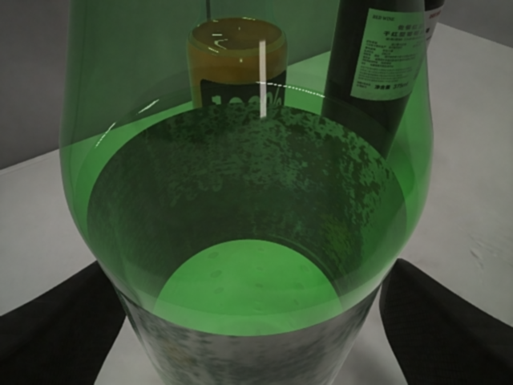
Query: The spot at column 495, row 265 closer than 0.09 m to the fingertips? True or false?
Result: false
Query: Exercise: find the lateral displacement from the fingertips to the spot at column 66, row 2. Report lengths in m.
Result: 0.140 to the left
Query: left or right of the gripper, the spot at column 0, row 97?
Result: left
Query: If we only count the gripper's forward direction, how far is the spot at column 66, row 2 from the fingertips? Report lengths in m.
Result: 0.192
Query: gripper pushed 0.1 m where it points... still short of the spot at column 0, row 97? True or false?
Result: true
Query: In the gripper's own coordinates, how far up or down is the spot at column 0, row 97 from its approach axis? Report lengths in m.
Result: 0.040 up
